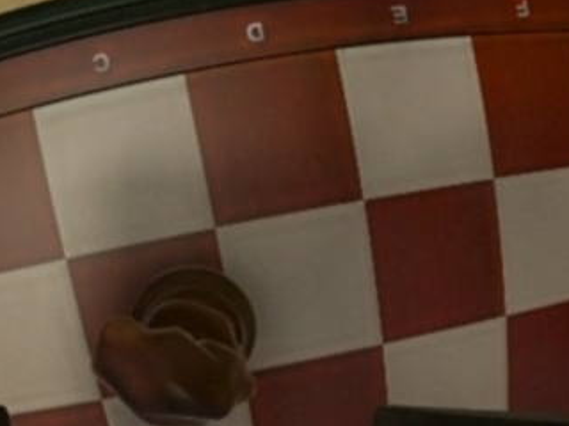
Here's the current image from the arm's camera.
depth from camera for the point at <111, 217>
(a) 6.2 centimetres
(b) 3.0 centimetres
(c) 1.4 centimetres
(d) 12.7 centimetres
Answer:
d
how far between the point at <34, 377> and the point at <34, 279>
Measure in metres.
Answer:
0.024 metres
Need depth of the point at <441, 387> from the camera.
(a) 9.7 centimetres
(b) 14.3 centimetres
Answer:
b
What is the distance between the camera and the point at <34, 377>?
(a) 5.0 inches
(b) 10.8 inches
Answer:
a
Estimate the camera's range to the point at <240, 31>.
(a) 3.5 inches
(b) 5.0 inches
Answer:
b
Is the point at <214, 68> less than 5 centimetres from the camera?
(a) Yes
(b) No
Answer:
b
